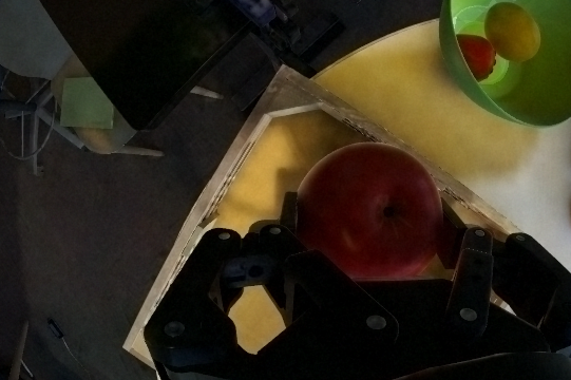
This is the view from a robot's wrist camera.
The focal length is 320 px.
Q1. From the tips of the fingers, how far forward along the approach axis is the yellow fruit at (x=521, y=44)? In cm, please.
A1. 9.6 centimetres

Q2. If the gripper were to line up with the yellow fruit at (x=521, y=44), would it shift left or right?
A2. right

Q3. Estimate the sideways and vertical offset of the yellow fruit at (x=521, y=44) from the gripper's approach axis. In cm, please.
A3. 15.6 centimetres to the right / 10.2 centimetres up

